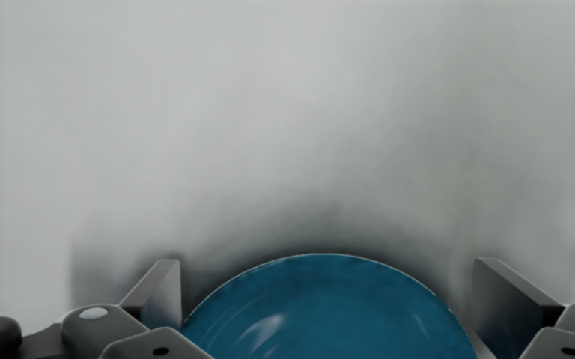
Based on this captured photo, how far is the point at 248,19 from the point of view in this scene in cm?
13.7

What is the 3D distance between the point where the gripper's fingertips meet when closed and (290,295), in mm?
14

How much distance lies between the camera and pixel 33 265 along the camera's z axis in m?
0.148

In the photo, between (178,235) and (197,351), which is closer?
(197,351)

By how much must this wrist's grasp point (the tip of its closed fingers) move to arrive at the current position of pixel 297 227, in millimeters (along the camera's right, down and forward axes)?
(-8, -17, -7)

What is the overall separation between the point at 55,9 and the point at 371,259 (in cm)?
11.7

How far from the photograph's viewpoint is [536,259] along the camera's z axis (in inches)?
5.84

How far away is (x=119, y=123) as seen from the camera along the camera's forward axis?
0.465 feet

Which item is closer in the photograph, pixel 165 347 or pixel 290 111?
pixel 165 347

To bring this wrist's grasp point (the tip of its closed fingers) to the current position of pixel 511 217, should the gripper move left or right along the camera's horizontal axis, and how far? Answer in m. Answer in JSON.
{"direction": "right", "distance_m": 0.056}

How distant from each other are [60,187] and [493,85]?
5.14 inches

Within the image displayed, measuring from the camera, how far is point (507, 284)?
119mm

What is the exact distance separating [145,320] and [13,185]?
70 millimetres

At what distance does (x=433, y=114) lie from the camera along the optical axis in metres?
0.142

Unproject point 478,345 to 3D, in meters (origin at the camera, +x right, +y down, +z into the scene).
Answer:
(0.060, 0.052, 0.152)

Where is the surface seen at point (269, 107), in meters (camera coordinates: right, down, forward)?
(-0.005, -0.021, 0.141)

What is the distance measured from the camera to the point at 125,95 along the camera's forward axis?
0.461ft

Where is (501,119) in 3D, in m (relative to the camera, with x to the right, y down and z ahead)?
(0.063, -0.018, 0.142)

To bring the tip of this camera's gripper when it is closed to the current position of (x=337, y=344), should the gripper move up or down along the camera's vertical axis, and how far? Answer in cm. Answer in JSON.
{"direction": "down", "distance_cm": 1.9}

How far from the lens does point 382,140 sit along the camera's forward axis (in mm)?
143

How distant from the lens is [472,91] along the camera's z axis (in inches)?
5.54

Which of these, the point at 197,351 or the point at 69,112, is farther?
the point at 69,112

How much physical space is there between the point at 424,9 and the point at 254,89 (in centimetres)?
5.3

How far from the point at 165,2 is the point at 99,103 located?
0.035m

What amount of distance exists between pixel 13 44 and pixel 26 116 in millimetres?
20
